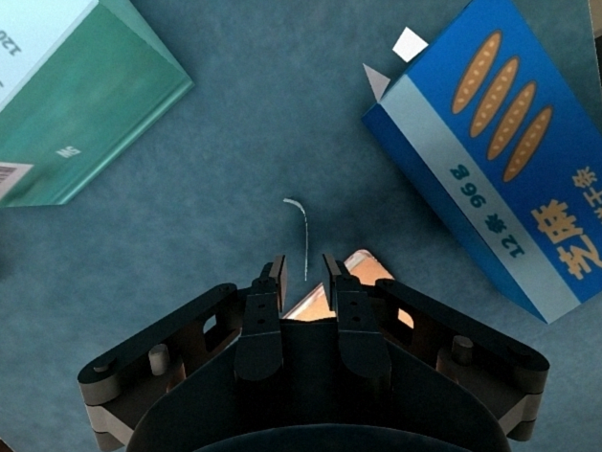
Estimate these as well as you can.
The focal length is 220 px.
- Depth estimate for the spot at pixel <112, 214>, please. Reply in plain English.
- Close to 7.7in.
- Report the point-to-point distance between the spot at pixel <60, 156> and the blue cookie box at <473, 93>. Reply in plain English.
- It's about 11.0in.
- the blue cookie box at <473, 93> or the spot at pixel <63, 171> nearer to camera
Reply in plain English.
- It's the blue cookie box at <473, 93>.
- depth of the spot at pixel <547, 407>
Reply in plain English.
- 9.9in from the camera.
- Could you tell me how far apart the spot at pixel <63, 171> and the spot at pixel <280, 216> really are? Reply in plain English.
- I'd say 6.7in.
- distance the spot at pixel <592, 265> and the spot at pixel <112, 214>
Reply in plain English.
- Straight line: 15.0in.
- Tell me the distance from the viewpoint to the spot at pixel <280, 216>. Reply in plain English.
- Approximately 7.8in.
